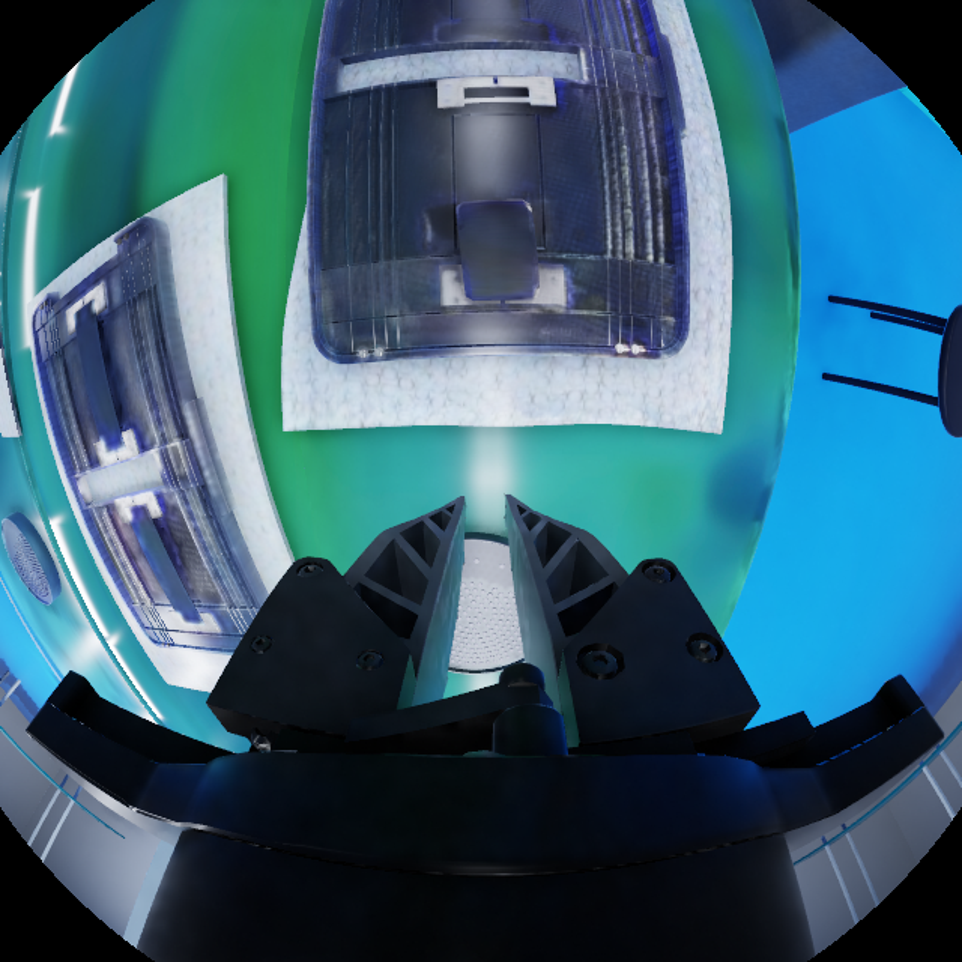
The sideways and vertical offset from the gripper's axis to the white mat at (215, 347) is 13.4 cm left and 5.8 cm up.
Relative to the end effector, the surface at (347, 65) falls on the left.
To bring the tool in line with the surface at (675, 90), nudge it right.
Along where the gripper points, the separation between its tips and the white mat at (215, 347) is 6.2 cm.
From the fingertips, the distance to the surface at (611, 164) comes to 15.5 cm.
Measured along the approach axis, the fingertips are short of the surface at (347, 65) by 6.2 cm.
